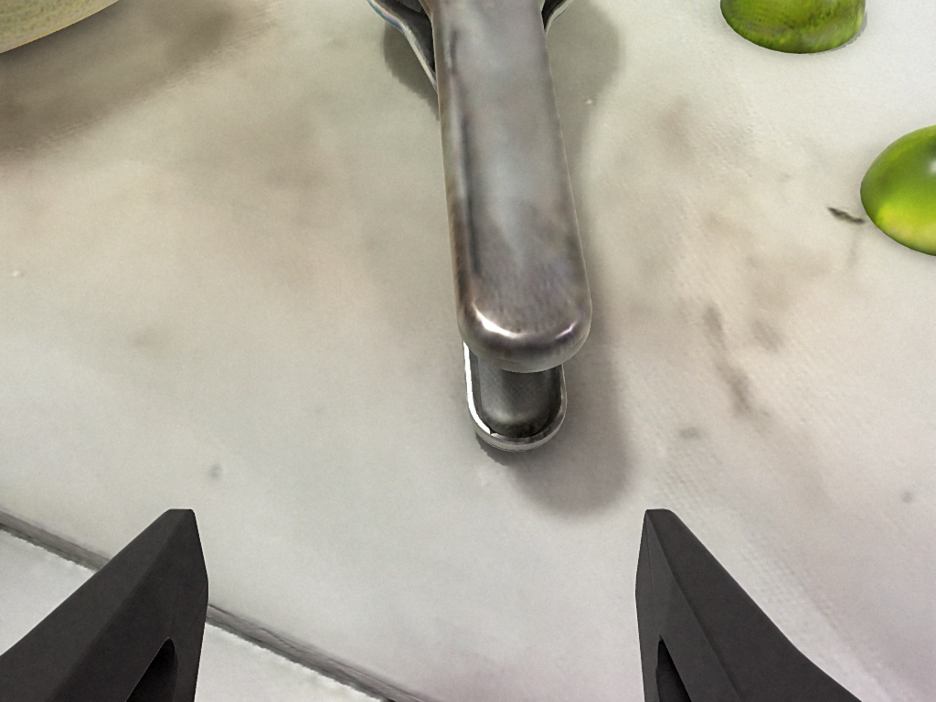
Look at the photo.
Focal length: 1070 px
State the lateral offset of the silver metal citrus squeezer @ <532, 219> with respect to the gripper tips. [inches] 0.7in right or so.
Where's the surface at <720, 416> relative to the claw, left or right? I'd say right.
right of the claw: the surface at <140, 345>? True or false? false
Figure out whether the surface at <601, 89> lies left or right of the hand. The answer is right.
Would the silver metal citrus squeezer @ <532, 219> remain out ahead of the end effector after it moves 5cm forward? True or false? true
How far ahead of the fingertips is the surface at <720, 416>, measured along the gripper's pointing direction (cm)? About 10.5cm along the axis.
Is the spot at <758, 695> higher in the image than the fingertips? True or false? False.
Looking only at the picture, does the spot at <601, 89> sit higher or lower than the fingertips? In the picture, the spot at <601, 89> appears higher than the fingertips.
